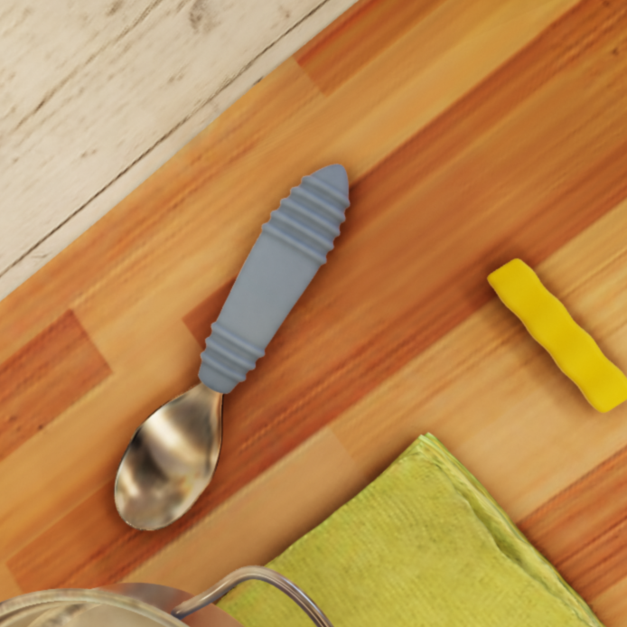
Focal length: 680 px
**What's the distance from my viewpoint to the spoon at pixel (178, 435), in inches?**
9.0 inches

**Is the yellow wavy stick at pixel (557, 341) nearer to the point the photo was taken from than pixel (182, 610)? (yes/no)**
no

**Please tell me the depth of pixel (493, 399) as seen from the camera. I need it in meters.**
0.214 meters

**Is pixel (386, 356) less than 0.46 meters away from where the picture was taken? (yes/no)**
yes

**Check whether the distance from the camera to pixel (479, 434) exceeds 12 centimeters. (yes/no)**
yes

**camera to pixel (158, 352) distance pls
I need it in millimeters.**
234 millimeters

